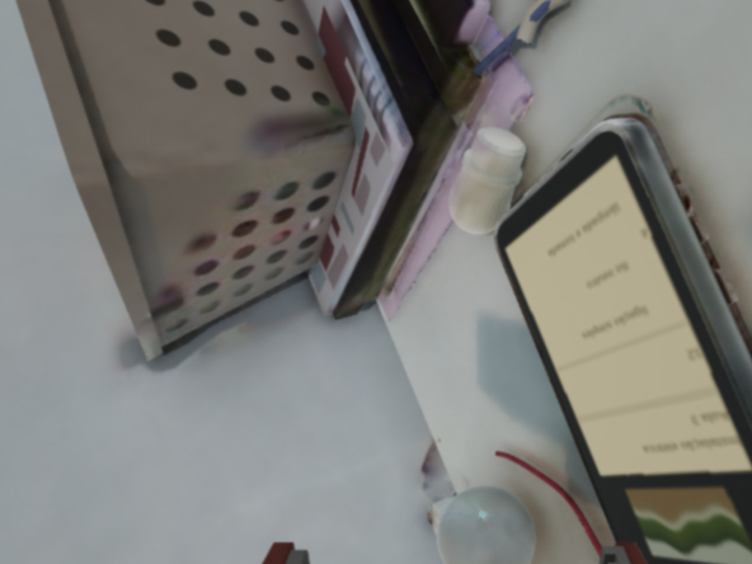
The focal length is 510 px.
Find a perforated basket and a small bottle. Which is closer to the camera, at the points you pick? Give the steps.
Perforated basket: at (248, 191), depth ≈ 23.5 cm
Small bottle: at (496, 178), depth ≈ 21.2 cm
Comparison: 21.2 < 23.5
Answer: small bottle
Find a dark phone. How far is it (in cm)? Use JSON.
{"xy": [653, 300], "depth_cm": 16.2}
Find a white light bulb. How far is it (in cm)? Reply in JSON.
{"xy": [474, 537], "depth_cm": 26.8}
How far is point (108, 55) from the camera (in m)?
0.192
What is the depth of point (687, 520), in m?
0.175
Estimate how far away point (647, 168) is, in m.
0.152
